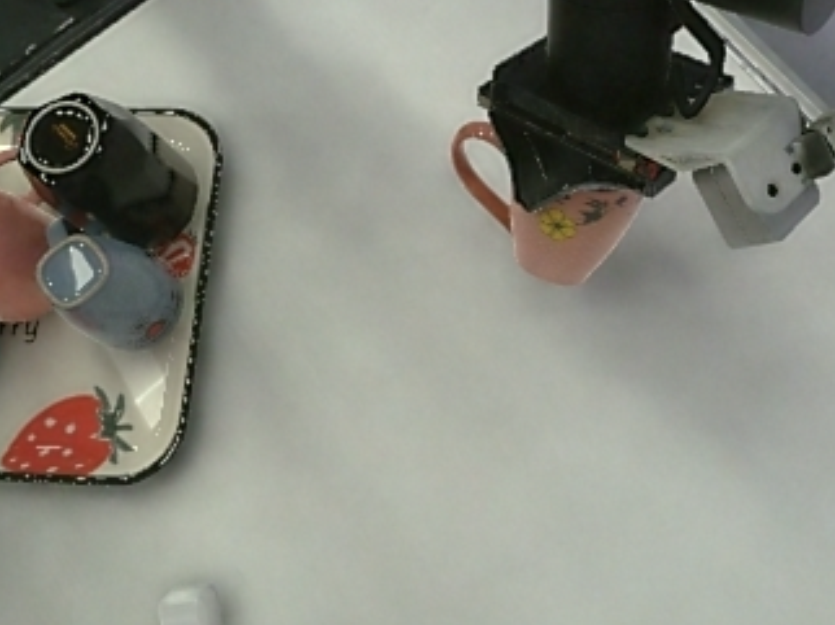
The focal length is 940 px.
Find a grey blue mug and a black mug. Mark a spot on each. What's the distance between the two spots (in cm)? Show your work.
Grey blue mug: pixel (79, 278), depth ≈ 57.3 cm
Black mug: pixel (92, 177), depth ≈ 57.1 cm
Difference across the image ≈ 6.2 cm
Depth difference = 57.3 - 57.1 = 0.2 cm
Straight-line distance = sqrt(difference across the image^2 + depth difference^2) = sqrt(6.2^2 + 0.2^2) = 6.2 cm
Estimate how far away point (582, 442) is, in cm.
60.5
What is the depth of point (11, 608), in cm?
61.1
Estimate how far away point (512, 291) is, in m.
0.637
